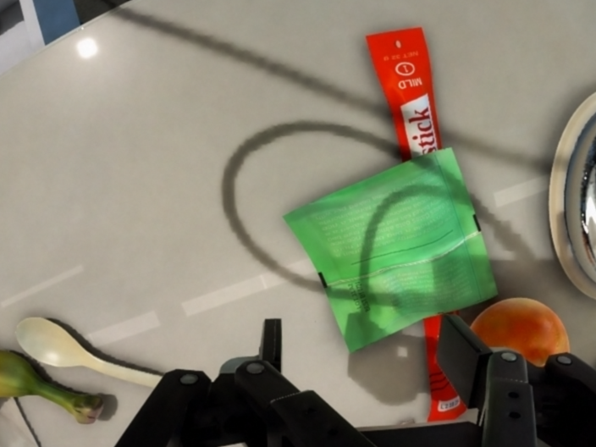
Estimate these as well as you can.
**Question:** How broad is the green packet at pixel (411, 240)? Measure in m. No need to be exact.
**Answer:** 0.10 m

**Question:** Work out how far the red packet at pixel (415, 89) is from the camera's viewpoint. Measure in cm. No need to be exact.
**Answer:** 21 cm

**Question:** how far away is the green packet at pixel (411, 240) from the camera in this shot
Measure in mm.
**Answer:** 223 mm

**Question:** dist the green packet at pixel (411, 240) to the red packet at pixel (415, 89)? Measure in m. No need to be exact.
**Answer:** 0.08 m

